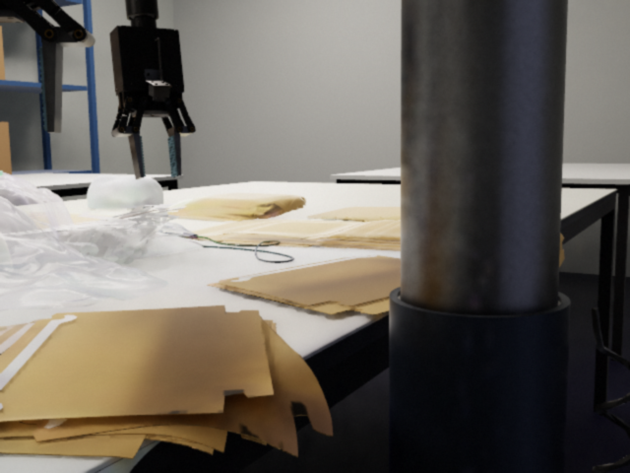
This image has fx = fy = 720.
1. So how far is pixel x=622, y=433 from the brown sheet at x=144, y=362?
Options: 88.1 inches | 60.2 inches
88.1 inches
2. So how far is pixel x=456, y=161 from pixel x=492, y=275?
Options: 1.8 inches | 0.4 inches | 3.7 inches | 0.9 inches
3.7 inches
3. So how far is pixel x=446, y=397 from pixel x=410, y=103?
Options: 1.4 inches | 9.5 inches | 5.1 inches | 2.7 inches
9.5 inches
4. So how far is pixel x=179, y=324 from pixel x=117, y=304?
Options: 6.8 inches | 12.5 inches
6.8 inches
5. Let me know the depth of the brown sheet at x=144, y=362.
Options: 8.3 inches | 5.0 inches | 22.8 inches | 13.7 inches
22.8 inches
